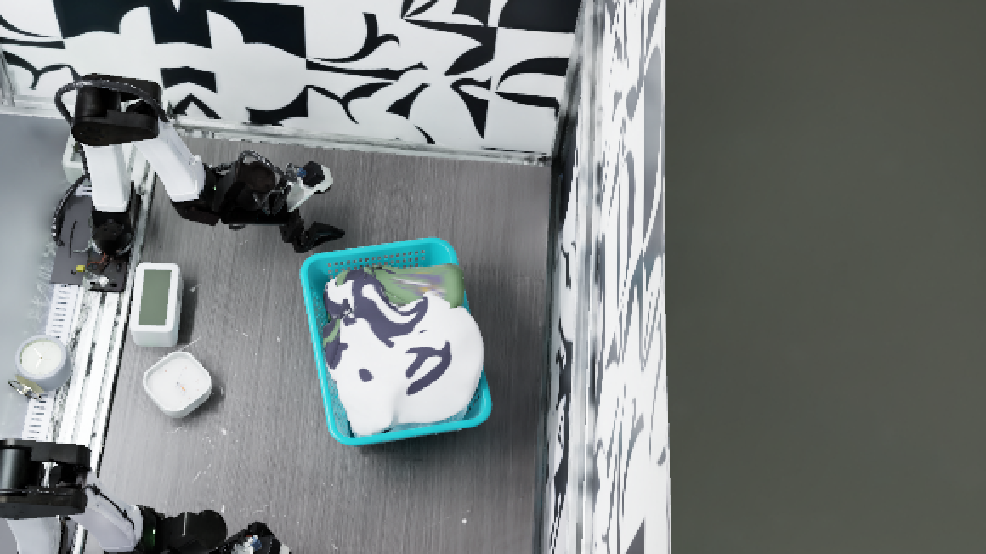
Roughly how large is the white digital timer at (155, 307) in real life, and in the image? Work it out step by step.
Real size ≈ 14.3 cm
Edge pixels: (152, 346), (160, 263)
Size in pixels = √((160 − 152)² + (346 − 263)²) = 83 px
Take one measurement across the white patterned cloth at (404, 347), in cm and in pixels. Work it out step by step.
Real size ≈ 25.2 cm
Edge pixels: (326, 360), (480, 336)
Size in pixels = √((480 − 326)² + (360 − 336)²) = 156 px
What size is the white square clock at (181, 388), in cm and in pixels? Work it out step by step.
Real size ≈ 10.0 cm
Edge pixels: (159, 361), (196, 406)
Size in pixels = √((196 − 159)² + (406 − 361)²) = 58 px
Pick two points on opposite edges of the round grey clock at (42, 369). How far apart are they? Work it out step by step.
Real size ≈ 9.3 cm
Edge pixels: (19, 346), (60, 387)
Size in pixels = √((60 − 19)² + (387 − 346)²) = 58 px
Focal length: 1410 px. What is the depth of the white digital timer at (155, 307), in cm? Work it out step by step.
Depth = focal length × real size ÷ size in pixels = 1410 × 14.3 ÷ 83 = 242.9 cm
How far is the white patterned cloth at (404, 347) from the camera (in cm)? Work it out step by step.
Depth = focal length × real size ÷ size in pixels = 1410 × 25.2 ÷ 156 = 227.8 cm
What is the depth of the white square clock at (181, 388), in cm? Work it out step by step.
Depth = focal length × real size ÷ size in pixels = 1410 × 10.0 ÷ 58 = 243.1 cm
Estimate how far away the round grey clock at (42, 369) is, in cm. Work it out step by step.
Depth = focal length × real size ÷ size in pixels = 1410 × 9.3 ÷ 58 = 226.1 cm
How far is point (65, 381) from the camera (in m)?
2.342
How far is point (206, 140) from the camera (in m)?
2.588
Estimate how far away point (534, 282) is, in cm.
249.1
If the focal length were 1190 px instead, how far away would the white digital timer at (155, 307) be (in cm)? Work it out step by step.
Depth = focal length × real size ÷ size in pixels = 1190 × 14.3 ÷ 83 = 205.0 cm
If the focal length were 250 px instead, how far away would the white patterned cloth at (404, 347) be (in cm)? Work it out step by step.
Depth = focal length × real size ÷ size in pixels = 250 × 25.2 ÷ 156 = 40.4 cm
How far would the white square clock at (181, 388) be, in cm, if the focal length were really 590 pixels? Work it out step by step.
Depth = focal length × real size ÷ size in pixels = 590 × 10.0 ÷ 58 = 101.7 cm
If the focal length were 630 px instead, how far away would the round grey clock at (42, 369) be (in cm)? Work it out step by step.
Depth = focal length × real size ÷ size in pixels = 630 × 9.3 ÷ 58 = 101.0 cm
